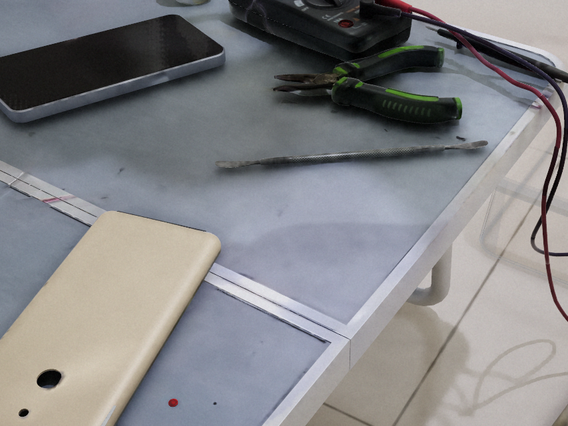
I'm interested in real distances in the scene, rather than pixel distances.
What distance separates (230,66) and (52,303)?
0.243 meters

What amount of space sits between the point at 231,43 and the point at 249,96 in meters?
0.072

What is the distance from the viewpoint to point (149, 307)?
42.6 cm

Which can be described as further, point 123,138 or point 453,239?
point 123,138

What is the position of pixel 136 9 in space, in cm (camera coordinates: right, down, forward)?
(-11.1, -15.4, 68.0)

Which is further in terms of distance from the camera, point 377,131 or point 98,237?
point 377,131

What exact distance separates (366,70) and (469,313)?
0.294 m

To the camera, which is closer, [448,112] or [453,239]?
[453,239]

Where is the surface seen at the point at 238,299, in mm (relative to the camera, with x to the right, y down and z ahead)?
(-22, 42, 441)

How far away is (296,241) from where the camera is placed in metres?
0.472

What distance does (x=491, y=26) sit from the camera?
3.895 feet

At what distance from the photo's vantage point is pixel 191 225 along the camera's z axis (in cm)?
48.4

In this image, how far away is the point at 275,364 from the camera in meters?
0.408

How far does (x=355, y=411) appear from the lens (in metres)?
0.708

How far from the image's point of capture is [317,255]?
18.25 inches

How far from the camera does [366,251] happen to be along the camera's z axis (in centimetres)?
46.5

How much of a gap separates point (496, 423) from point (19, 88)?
432 mm

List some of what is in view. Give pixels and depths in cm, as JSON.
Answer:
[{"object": "grey metal spudger", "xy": [295, 160], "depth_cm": 52.1}, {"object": "black test lead plug", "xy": [372, 8], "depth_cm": 59.0}, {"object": "phone", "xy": [68, 68], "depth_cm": 59.2}]
